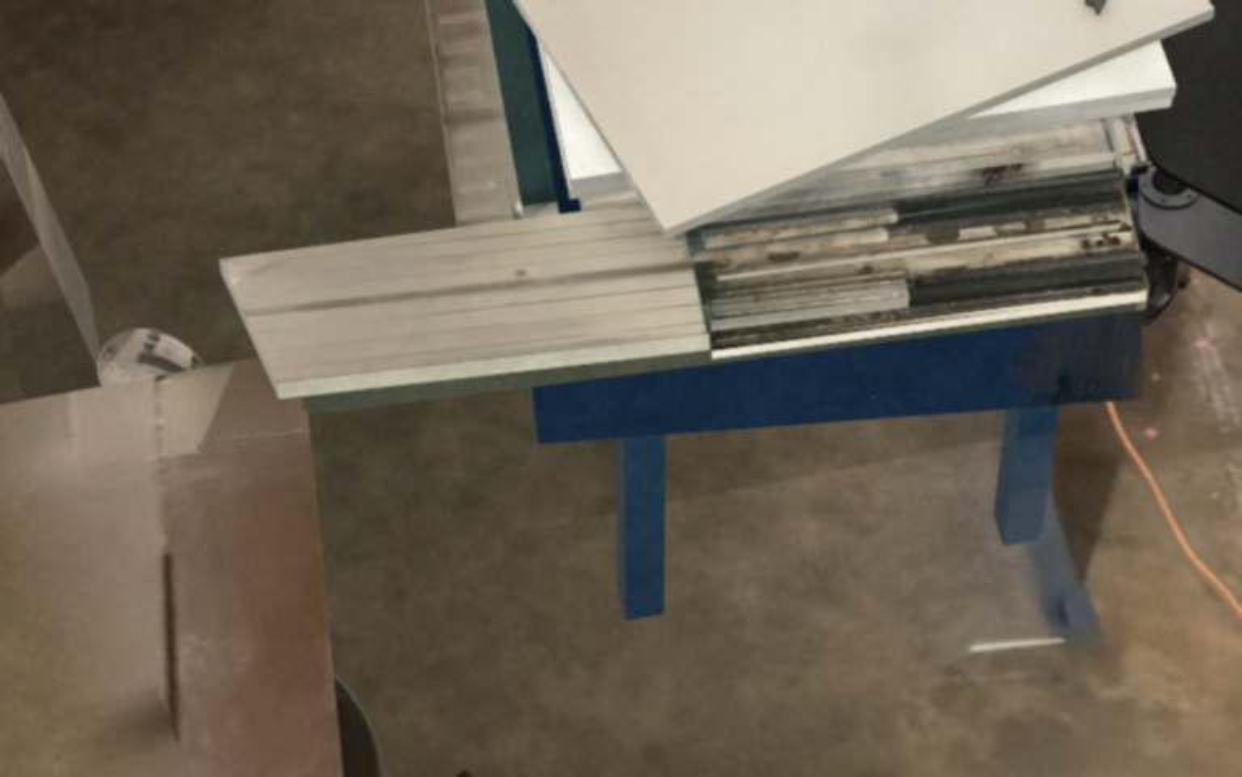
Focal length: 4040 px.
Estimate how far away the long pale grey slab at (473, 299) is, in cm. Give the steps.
Real size: about 49.8 cm
Endpoints: (245, 325), (695, 274)
Size in the image = sqrt((695 - 245)^2 + (325 - 274)^2) = 453 px
Depth = focal length * real size / size in the image = 4040 * 49.8 / 453 = 444.1 cm
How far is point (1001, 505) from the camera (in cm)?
517.6
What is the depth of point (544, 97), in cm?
470.8
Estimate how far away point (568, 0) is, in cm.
466.4
